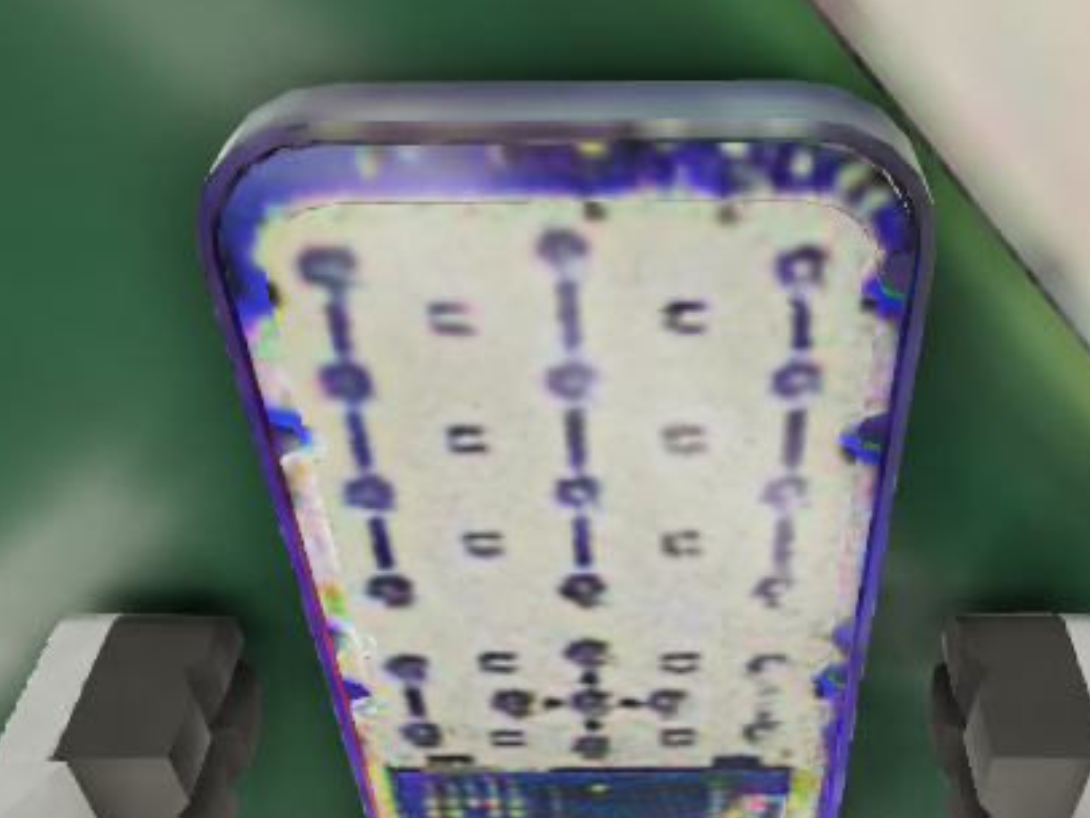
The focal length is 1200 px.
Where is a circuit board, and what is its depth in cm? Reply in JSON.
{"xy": [647, 313], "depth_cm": 8.2}
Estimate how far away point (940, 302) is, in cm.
9.3
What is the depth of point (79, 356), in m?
0.096
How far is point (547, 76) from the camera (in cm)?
8.1
